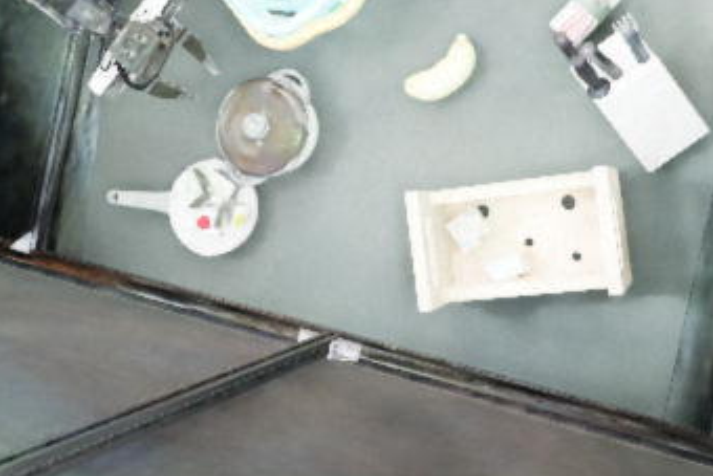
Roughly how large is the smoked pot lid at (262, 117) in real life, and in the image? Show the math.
Actual span ≈ 11.7 cm
Opposite edges: (262, 78), (262, 178)
Span in the image = 178 - 78 = 100 px
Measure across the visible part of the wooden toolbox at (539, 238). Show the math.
Actual span ≈ 21.2 cm
Opposite edges: (413, 255), (624, 228)
Span in the image = sqrt((624 - 413)^2 + (255 - 228)^2) = 213 px
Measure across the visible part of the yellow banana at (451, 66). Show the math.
Actual span ≈ 8.6 cm
Opposite edges: (415, 97), (473, 49)
Span in the image = sqrt((473 - 415)^2 + (97 - 49)^2) = 75 px
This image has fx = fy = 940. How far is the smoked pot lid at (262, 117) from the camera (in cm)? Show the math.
Distance = focal length * actual span / span in the image = 940 * 11.7 / 100 = 110.0 cm
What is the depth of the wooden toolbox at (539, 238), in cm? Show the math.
Distance = focal length * actual span / span in the image = 940 * 21.2 / 213 = 93.6 cm
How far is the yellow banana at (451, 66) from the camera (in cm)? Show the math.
Distance = focal length * actual span / span in the image = 940 * 8.6 / 75 = 107.8 cm
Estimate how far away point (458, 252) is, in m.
1.073
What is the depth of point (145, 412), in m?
0.711
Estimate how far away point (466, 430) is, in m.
0.908
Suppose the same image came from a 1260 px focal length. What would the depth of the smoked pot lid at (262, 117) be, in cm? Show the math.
Distance = focal length * actual span / span in the image = 1260 * 11.7 / 100 = 147.4 cm
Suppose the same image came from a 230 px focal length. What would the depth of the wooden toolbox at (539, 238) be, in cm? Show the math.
Distance = focal length * actual span / span in the image = 230 * 21.2 / 213 = 22.9 cm
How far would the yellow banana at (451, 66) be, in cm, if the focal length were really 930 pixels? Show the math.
Distance = focal length * actual span / span in the image = 930 * 8.6 / 75 = 106.6 cm
